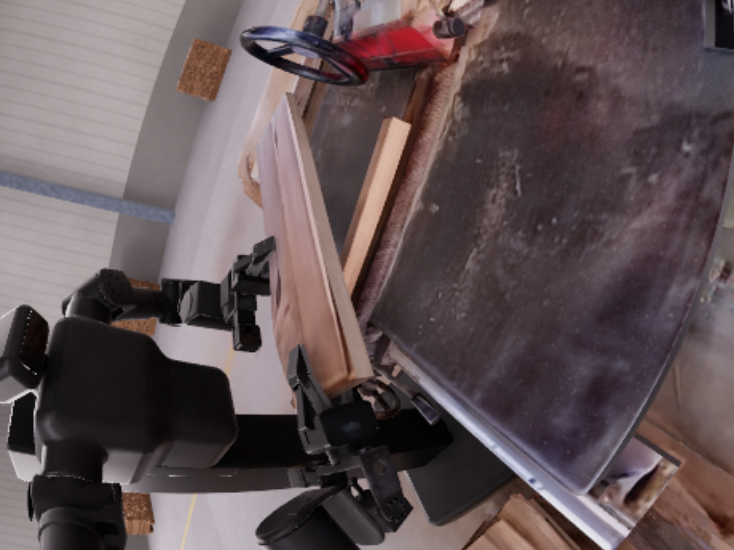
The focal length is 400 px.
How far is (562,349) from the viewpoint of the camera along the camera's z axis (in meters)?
0.391

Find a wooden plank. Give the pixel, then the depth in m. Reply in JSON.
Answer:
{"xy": [316, 310], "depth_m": 0.503}

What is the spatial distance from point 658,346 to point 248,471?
31.91 inches

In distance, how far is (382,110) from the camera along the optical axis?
71.9 cm

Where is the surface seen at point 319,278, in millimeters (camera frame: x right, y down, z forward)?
(-60, 4, 506)

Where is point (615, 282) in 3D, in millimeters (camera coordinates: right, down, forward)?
(252, 13, 353)

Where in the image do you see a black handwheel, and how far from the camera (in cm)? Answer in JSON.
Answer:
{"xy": [299, 40], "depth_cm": 47.8}

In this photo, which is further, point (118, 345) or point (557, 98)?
point (118, 345)

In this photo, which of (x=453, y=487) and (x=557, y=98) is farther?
(x=453, y=487)

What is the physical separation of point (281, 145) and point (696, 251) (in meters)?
0.621

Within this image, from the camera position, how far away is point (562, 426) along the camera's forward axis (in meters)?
0.372

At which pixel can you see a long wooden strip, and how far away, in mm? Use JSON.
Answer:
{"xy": [390, 134], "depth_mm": 585}

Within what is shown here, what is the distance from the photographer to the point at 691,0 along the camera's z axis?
0.264m

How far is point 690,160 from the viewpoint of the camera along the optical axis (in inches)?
11.48

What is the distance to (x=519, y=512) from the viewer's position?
0.542 metres

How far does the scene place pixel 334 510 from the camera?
399 millimetres

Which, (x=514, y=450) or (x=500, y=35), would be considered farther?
(x=500, y=35)

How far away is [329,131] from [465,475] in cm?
106.8

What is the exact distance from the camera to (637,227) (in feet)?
1.110

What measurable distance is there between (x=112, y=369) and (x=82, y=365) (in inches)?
2.10
